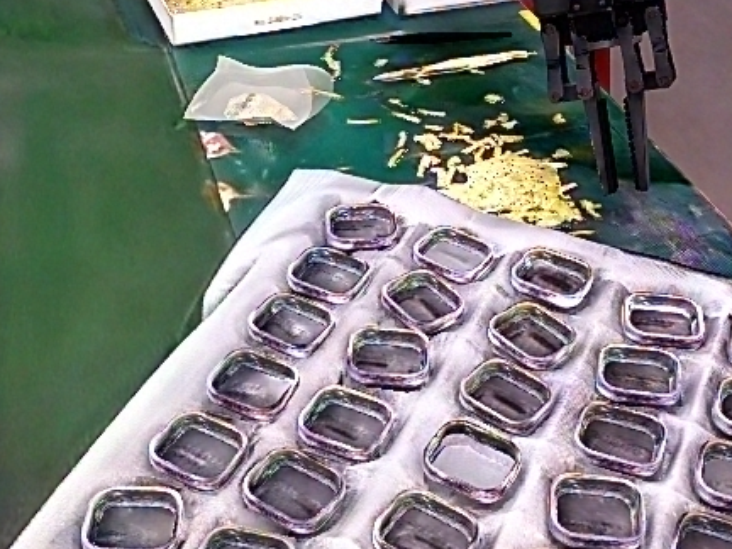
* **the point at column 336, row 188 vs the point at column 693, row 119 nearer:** The point at column 336, row 188
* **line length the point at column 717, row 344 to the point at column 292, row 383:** 26 centimetres
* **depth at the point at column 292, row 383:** 64 centimetres
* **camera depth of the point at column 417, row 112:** 91 centimetres
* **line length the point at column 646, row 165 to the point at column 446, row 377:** 21 centimetres
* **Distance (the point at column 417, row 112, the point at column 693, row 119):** 156 centimetres
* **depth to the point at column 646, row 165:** 74 centimetres
